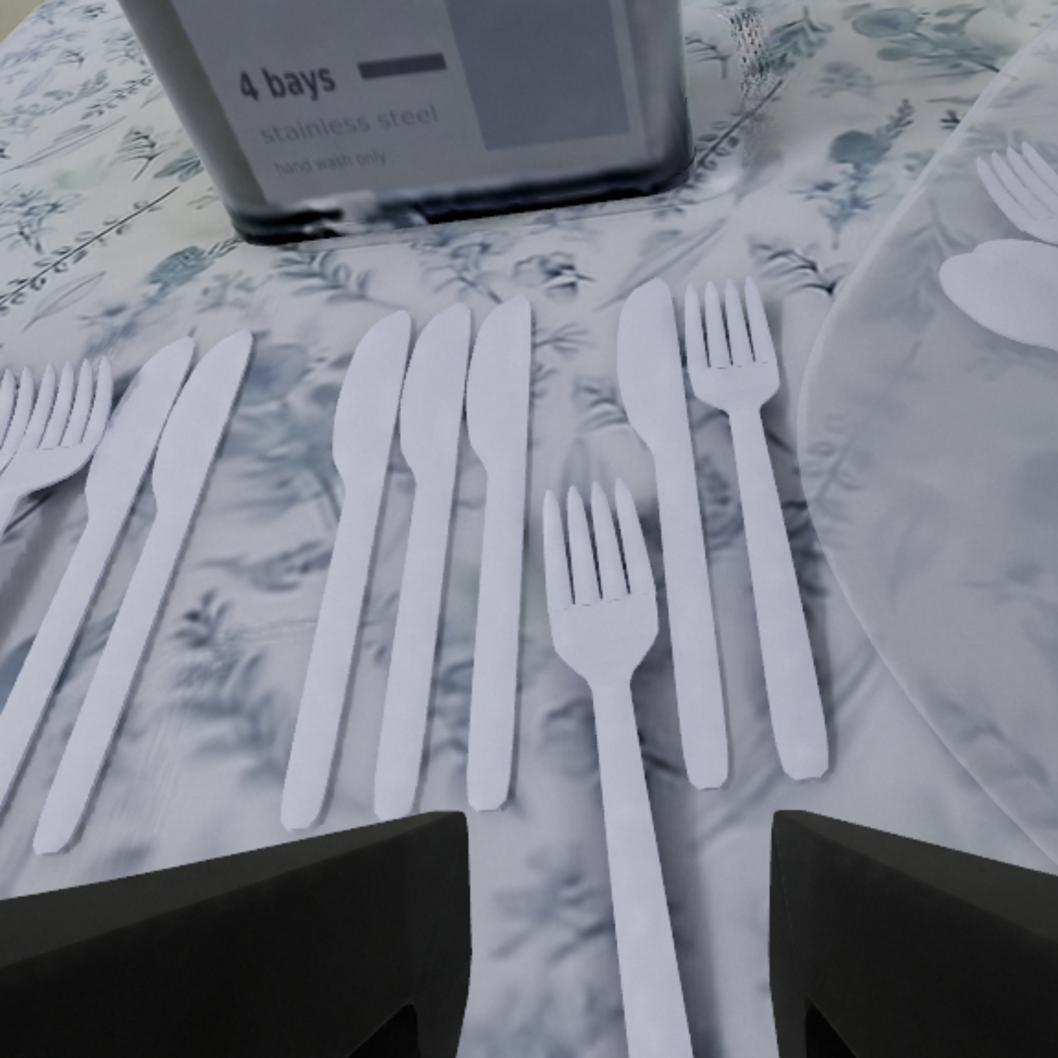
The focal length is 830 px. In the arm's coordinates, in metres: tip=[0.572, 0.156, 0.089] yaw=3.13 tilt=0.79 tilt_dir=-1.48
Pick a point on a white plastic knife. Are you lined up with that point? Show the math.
White plastic knife: at (654, 318)
Going straight down, the gripper lands at: (695, 1042)
Error right in the image ≈ -0.006 m
Error up in the image ≈ 0.194 m
Image right, in the arm's axes = (cos(yaw), sin(yaw)) = (cos(3.13), sin(3.13)) = (-1.000, 0.012)
Image up, in the arm's axes = (-sin(yaw), cos(yaw)) = (-0.012, -1.000)
Move = error right × image right + error up × image up = -0.006 × (-1.000, 0.012) + 0.194 × (-0.012, -1.000) = (0.004, -0.194) m
New position = tip + move = (0.572, 0.156) + (0.004, -0.194) = (0.576, -0.038) m
Length of the move = √(0.004² + (-0.194)²) = 0.194 m
Lined up (within 0.02 m)? 0.194 ≥ 0.02, so no
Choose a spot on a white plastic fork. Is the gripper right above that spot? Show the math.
White plastic fork: at (597, 652)
Going straight down, the gripper lands at: (695, 1042)
Error right in the image ≈ -0.019 m
Error up in the image ≈ 0.075 m
Image right, in the arm's axes = (cos(yaw), sin(yaw)) = (cos(3.13), sin(3.13)) = (-1.000, 0.012)
Image up, in the arm's axes = (-sin(yaw), cos(yaw)) = (-0.012, -1.000)
Move = error right × image right + error up × image up = -0.019 × (-1.000, 0.012) + 0.075 × (-0.012, -1.000) = (0.018, -0.075) m
New position = tip + move = (0.572, 0.156) + (0.018, -0.075) = (0.590, 0.081) m
Length of the move = √(0.018² + (-0.075)²) = 0.077 m
Lined up (within 0.02 m)? 0.077 ≥ 0.02, so no
